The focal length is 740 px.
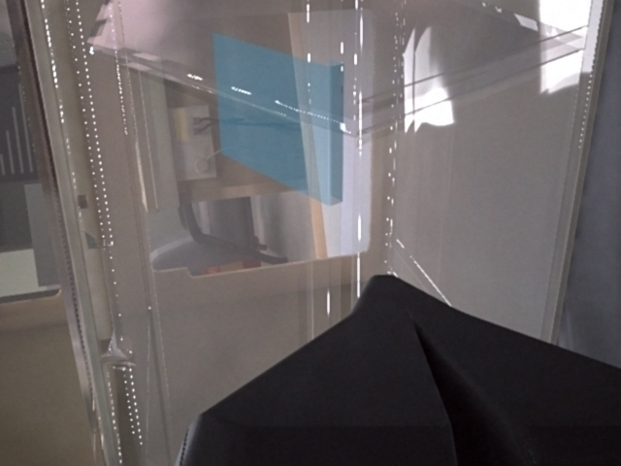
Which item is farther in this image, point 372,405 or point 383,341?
point 383,341

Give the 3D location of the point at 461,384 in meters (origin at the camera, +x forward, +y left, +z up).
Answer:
(0.068, -0.014, -0.014)

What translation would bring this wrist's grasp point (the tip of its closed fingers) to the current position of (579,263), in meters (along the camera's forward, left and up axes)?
(0.061, -0.057, 0.005)

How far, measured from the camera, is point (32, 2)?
161 mm

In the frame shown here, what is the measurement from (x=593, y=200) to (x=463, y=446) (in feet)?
0.427

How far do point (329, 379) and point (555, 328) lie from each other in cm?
15.5

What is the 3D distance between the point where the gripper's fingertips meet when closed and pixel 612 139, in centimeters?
7.9

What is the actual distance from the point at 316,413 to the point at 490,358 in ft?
0.075

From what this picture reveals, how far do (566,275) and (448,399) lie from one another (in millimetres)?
135

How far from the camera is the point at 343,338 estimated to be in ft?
0.260

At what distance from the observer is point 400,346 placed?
0.249 ft

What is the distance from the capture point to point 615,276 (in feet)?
0.582

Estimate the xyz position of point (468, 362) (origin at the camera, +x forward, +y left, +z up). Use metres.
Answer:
(0.070, -0.015, -0.012)

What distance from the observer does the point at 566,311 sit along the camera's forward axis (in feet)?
0.657

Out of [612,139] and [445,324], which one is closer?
[445,324]

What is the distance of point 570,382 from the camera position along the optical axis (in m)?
0.063

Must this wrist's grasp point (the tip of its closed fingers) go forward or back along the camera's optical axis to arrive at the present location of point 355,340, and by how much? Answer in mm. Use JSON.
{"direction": "back", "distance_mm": 52}

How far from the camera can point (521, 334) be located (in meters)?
0.081

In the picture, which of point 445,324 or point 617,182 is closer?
point 445,324

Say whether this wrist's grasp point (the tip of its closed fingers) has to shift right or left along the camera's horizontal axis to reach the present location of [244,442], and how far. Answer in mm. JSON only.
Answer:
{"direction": "left", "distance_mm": 17}

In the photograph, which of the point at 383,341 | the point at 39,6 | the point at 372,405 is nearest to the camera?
the point at 372,405

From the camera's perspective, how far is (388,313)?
3.65 inches

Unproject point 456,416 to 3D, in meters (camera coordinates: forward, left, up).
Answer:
(0.070, -0.014, -0.017)

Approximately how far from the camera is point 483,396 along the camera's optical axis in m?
0.061

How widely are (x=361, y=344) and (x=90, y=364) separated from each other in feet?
0.479

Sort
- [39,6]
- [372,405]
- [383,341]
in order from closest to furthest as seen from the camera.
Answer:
[372,405]
[383,341]
[39,6]
